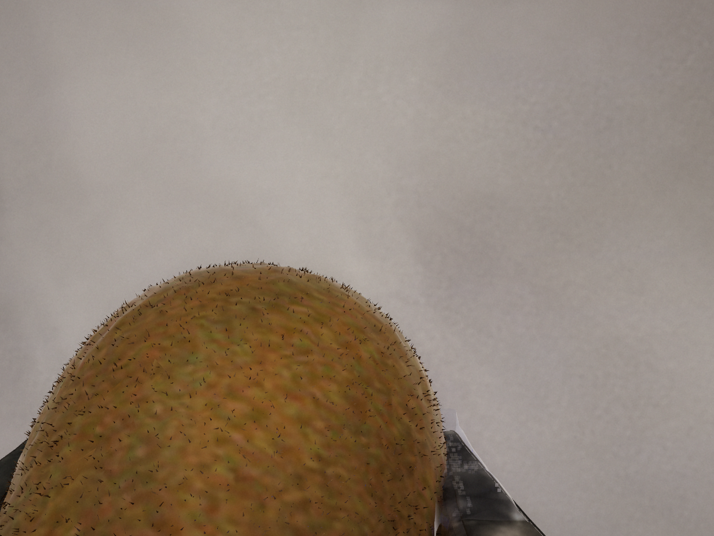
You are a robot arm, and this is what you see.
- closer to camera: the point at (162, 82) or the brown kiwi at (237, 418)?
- The brown kiwi at (237, 418), I think.
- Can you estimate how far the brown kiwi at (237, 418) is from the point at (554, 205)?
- Approximately 4.4 inches.
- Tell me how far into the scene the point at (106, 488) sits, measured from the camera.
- Around 3.2 inches.
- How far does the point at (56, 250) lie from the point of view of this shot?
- It's about 7.4 inches away.
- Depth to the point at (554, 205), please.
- 7.1 inches or so.
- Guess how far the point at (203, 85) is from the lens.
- Looks like 7.2 inches.
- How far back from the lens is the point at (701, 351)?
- Roughly 7.0 inches.
